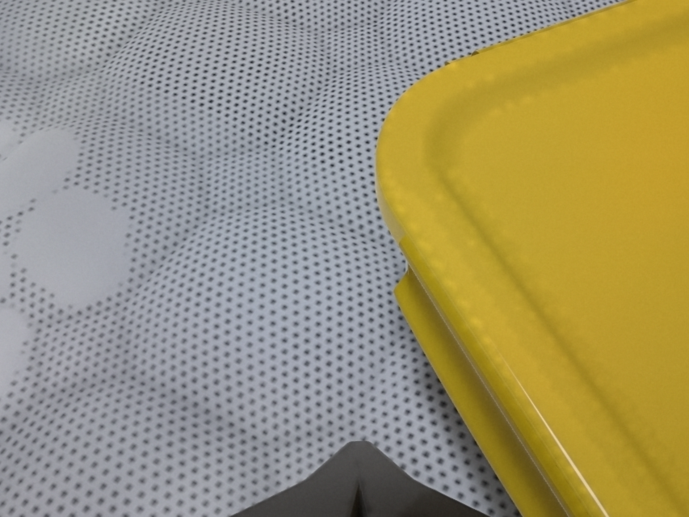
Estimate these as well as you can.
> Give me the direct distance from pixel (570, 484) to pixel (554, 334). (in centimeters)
2.7 cm.
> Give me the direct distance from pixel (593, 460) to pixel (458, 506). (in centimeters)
4.4 cm.
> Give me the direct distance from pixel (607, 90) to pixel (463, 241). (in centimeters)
5.8 cm.
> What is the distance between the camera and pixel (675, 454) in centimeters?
11.5 cm.
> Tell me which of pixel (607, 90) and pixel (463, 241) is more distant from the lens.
Pixel (607, 90).
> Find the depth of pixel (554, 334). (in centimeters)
12.6 cm.
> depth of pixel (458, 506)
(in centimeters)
7.8 cm.
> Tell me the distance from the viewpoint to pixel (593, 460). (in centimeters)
11.2 cm.
